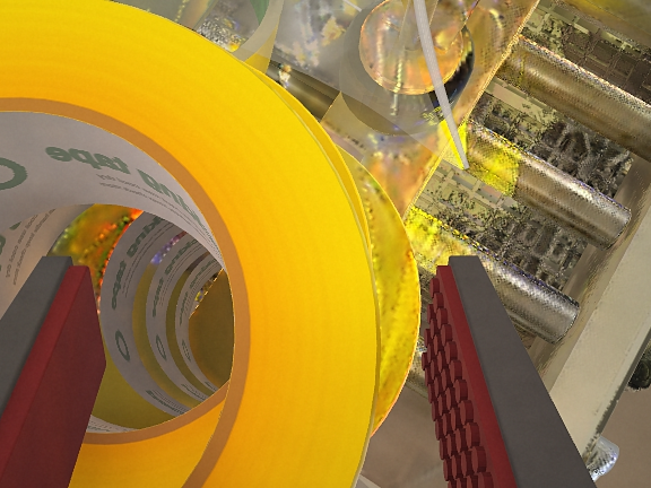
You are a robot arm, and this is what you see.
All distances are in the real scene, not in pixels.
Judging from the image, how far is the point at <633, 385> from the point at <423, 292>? 28.5 cm
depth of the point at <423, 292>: 102.5 cm
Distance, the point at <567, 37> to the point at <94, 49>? 91.9 cm
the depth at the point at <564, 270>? 88.5 cm
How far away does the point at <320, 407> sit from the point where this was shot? 11.7 cm
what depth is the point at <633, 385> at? 85.6 cm
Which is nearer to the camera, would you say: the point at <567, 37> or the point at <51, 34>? the point at <51, 34>
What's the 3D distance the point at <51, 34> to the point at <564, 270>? 82.5 cm
